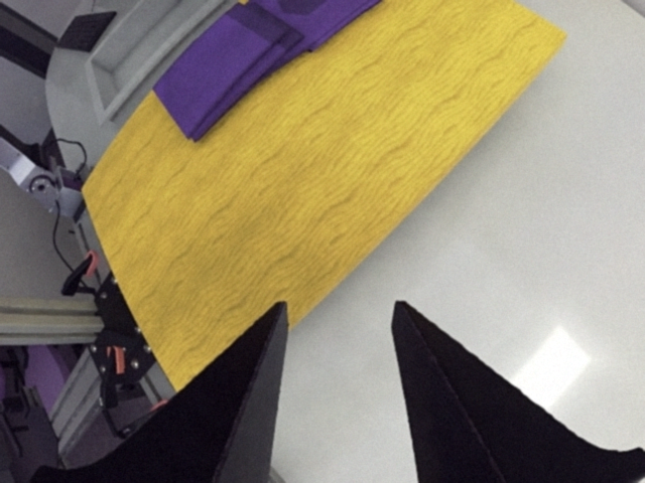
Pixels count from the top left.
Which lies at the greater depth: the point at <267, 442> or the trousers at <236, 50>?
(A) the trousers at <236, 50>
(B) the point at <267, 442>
(A)
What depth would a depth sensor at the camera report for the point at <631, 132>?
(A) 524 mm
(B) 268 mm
(B)
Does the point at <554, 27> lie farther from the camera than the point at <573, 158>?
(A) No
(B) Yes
(A)
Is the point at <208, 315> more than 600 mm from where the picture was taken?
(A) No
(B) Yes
(A)
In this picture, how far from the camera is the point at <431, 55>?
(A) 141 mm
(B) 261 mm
(B)
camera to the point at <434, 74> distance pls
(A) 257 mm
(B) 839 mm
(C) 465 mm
(A)
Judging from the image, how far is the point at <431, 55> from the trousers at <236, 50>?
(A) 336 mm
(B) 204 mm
(B)
